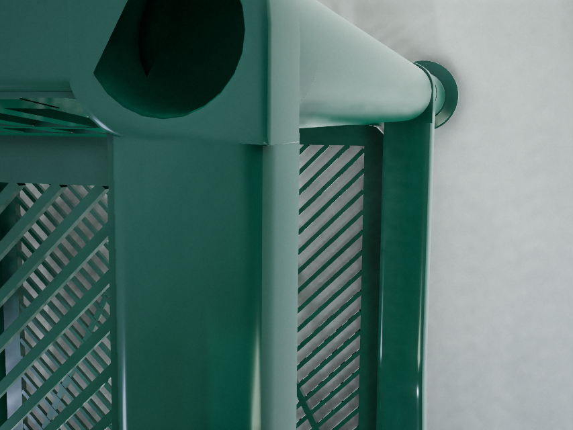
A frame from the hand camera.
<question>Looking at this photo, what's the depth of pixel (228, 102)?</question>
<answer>7.4 cm, roughly.</answer>
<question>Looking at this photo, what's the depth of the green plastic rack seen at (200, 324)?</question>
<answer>7.8 cm, roughly.</answer>
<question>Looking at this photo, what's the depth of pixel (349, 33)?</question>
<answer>12.3 cm, roughly.</answer>
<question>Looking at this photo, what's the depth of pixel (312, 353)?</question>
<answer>36.5 cm, roughly.</answer>
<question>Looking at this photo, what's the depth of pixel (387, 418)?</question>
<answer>30.5 cm, roughly.</answer>
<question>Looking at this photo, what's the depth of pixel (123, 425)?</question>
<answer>8.2 cm, roughly.</answer>
